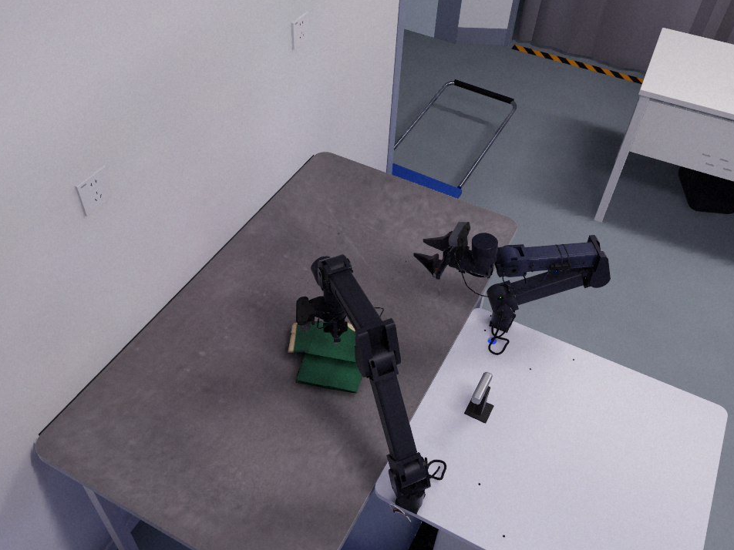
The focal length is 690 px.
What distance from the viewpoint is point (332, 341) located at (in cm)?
188.7

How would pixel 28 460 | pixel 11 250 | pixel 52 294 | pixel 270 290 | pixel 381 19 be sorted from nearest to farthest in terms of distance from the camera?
pixel 11 250 < pixel 52 294 < pixel 28 460 < pixel 270 290 < pixel 381 19

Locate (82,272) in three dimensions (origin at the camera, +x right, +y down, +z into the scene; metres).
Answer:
(-0.661, -0.006, 1.618)

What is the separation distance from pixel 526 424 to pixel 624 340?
53.86 inches

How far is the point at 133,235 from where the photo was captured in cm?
173.7

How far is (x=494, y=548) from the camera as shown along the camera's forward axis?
153.8 centimetres

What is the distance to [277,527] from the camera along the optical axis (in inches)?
61.48

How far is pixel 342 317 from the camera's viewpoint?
1730 mm

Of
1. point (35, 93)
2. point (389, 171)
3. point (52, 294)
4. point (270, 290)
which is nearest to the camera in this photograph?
point (35, 93)

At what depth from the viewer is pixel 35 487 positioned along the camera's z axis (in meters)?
1.763

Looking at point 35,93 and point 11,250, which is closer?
point 35,93

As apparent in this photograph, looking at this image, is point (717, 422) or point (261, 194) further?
point (261, 194)

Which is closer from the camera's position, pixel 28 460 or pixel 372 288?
pixel 28 460

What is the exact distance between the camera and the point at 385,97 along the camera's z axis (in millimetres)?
2921

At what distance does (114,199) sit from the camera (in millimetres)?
1621

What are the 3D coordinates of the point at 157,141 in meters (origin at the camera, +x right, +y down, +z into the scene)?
(-0.508, -0.325, 1.683)

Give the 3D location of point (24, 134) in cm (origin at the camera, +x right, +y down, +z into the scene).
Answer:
(-65.2, -26.8, 132.1)

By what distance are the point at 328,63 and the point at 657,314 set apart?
1813mm

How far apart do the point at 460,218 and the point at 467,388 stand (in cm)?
67.8

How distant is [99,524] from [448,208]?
1478mm

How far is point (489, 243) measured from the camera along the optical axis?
1.732 meters

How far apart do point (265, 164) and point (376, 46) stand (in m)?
0.768

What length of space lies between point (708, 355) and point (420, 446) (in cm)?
177.0
